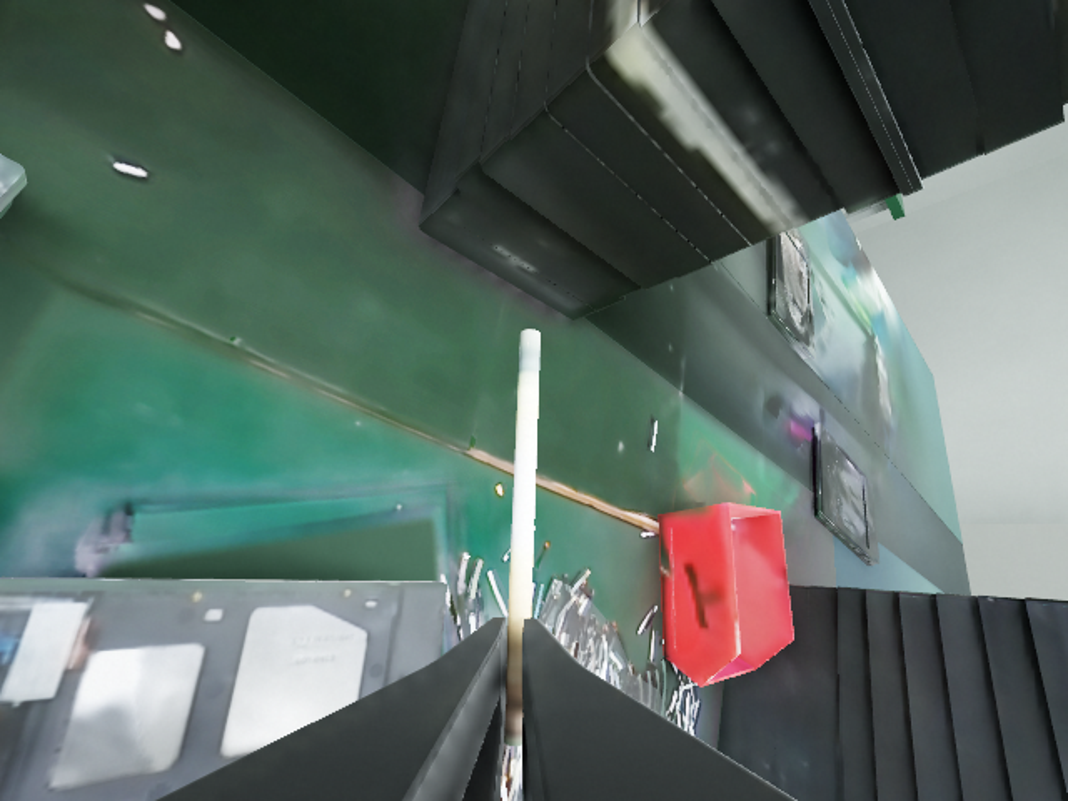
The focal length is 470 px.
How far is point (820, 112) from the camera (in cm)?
20.7
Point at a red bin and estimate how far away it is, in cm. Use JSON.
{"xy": [713, 561], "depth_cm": 37.9}
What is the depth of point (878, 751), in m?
0.347
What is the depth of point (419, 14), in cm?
35.2
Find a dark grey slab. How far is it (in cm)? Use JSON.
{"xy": [937, 756], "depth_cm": 32.3}
